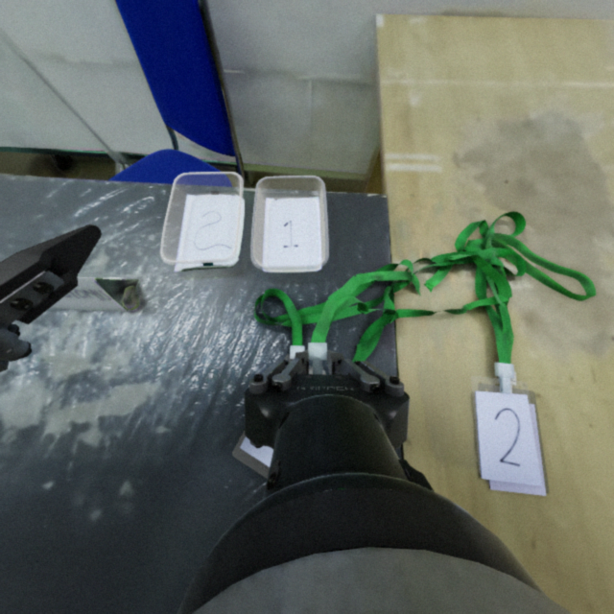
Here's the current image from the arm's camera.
How far is the white badge at (520, 456) away from the clear plastic tray at (209, 235) (m)? Roughly is fine. 0.55 m
Camera-to-clear plastic tray at (209, 235) range (m)? Roughly is fine. 0.35 m
Tell me which of the surface at (348, 98) and the white badge at (520, 456) sits nearer to the lens. The white badge at (520, 456)
what is distance between the surface at (346, 385) and the surface at (566, 467)
I need it in m. Roughly is fine. 0.37 m
